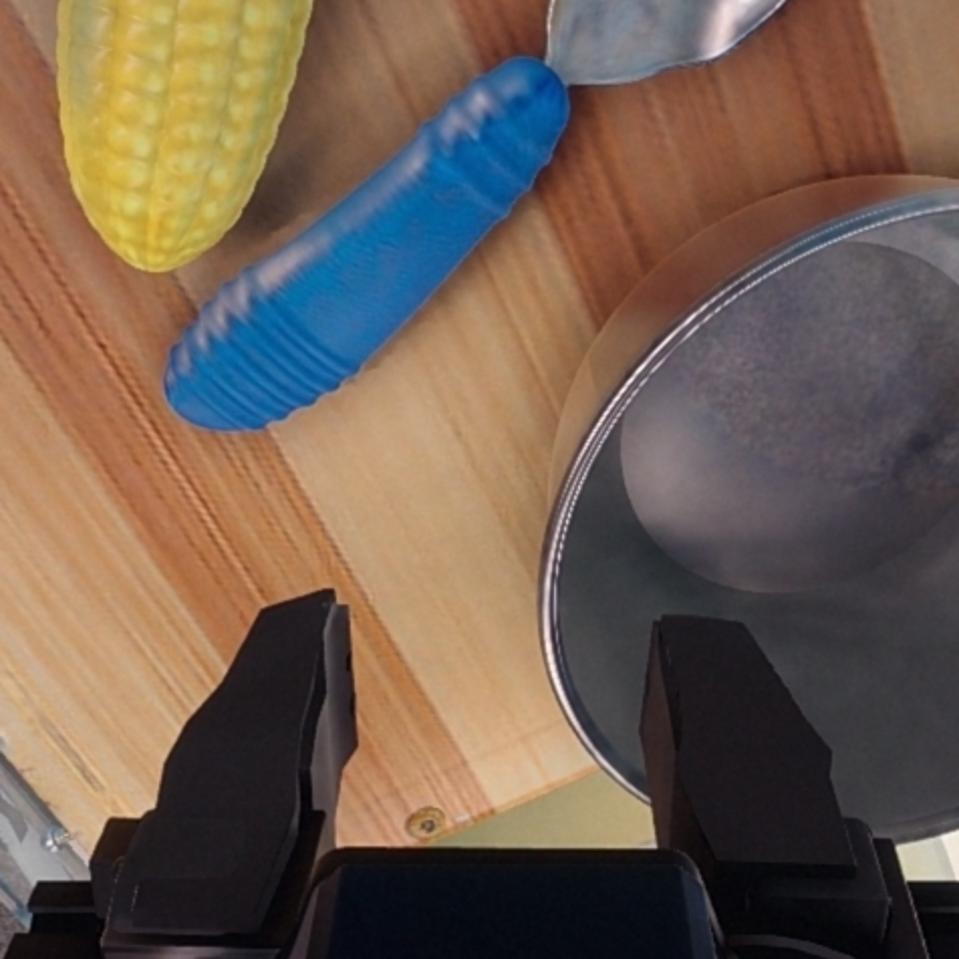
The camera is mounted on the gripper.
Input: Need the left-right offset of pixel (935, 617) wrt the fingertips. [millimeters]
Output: Right: 83mm.
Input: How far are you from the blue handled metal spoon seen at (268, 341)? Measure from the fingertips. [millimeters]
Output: 67mm.
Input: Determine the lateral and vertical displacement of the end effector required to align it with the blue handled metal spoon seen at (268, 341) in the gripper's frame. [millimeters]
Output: Left: 37mm / up: 29mm.
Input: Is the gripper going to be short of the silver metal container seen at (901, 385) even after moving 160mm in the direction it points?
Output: No.
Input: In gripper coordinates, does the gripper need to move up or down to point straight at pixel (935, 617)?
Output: Down.
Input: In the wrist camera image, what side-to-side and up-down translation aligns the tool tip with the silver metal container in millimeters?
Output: Right: 71mm / up: 7mm.
